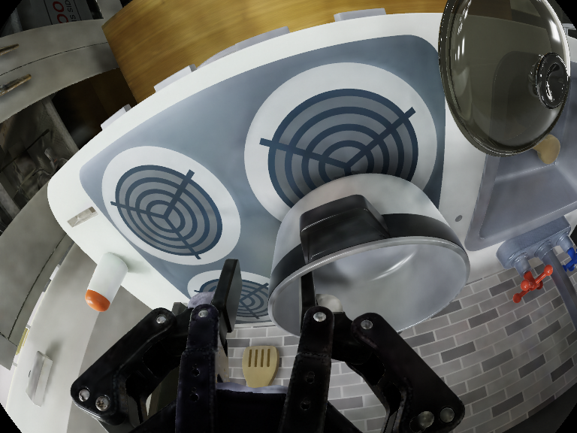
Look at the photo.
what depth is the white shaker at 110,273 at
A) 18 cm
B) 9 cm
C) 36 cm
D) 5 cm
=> A) 18 cm
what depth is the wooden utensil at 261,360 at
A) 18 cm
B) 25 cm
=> B) 25 cm
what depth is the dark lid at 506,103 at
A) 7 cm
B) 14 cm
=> A) 7 cm
